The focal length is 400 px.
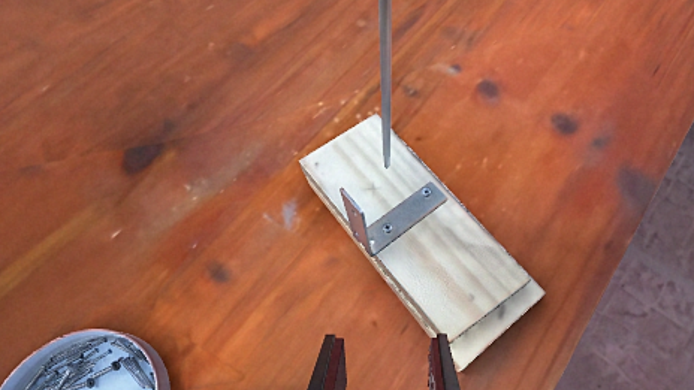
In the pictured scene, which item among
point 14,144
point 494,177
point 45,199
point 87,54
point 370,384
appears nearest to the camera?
point 370,384

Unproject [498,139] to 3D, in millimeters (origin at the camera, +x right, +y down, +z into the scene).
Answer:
(122, -43, 304)

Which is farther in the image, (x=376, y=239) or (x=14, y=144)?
(x=14, y=144)

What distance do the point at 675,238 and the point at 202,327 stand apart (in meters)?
1.31

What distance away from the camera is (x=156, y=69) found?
0.38 meters

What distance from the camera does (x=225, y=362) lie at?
25.1cm

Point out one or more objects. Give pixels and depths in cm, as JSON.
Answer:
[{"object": "small pine board", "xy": [453, 281], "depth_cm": 22.4}]

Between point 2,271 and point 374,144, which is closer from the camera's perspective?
point 374,144

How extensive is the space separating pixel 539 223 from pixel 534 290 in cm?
5.8

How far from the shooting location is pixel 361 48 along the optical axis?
1.201 ft

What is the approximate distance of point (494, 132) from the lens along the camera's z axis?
0.31 meters

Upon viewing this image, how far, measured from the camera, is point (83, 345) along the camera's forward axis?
26.3 centimetres

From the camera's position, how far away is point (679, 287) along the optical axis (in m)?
0.97

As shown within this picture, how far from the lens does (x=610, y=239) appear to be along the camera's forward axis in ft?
0.83

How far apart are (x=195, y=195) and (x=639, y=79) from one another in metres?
0.37

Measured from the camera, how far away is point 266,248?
0.28 m

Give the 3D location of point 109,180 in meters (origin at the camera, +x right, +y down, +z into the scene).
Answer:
(-0.173, -0.009, 0.328)

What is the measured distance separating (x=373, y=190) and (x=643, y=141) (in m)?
0.22
